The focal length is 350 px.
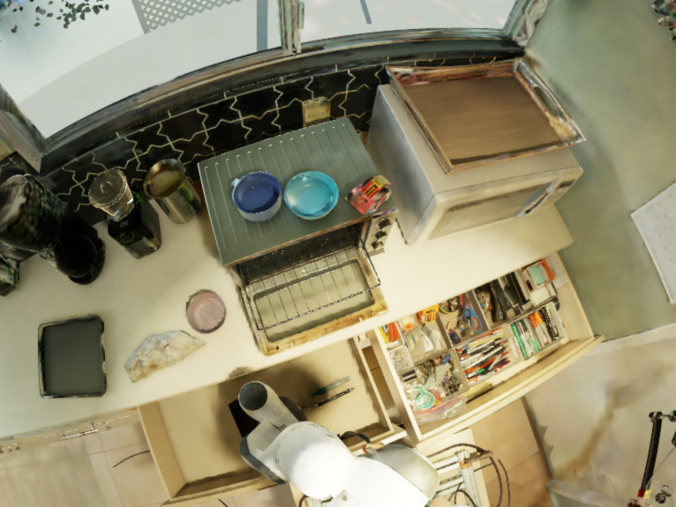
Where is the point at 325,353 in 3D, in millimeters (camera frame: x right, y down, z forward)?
(-44, 329, 1116)

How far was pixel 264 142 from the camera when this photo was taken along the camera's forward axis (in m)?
0.843

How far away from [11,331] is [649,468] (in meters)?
2.029

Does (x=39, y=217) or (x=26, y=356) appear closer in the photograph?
(x=39, y=217)

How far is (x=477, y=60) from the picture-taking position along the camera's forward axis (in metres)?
0.977

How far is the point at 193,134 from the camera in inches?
35.12

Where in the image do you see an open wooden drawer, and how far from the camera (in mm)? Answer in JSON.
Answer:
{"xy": [576, 329], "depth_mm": 1085}

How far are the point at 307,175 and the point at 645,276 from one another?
3.437 feet

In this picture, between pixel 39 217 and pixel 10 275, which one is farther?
pixel 10 275

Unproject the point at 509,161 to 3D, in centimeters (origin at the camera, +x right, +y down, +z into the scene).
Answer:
(43.8, -24.2, 79.8)

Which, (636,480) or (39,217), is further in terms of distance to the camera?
(636,480)

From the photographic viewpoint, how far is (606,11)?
23.35 inches

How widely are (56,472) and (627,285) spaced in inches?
123.42

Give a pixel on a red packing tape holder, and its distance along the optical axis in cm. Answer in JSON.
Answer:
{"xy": [367, 201], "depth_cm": 75.8}

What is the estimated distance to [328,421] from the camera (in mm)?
1034

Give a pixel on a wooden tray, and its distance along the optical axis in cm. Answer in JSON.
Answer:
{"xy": [476, 120], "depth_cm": 84.1}

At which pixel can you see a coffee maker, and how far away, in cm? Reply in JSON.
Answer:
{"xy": [23, 215], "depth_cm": 58.8}

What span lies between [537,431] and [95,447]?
105.76 inches

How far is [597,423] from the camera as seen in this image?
44.85 inches

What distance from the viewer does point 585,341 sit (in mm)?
1001

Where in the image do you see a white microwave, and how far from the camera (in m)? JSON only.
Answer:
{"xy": [427, 217], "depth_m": 0.817}

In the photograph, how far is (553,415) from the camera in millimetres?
1474

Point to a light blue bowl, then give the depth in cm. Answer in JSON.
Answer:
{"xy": [319, 196], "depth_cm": 78.5}
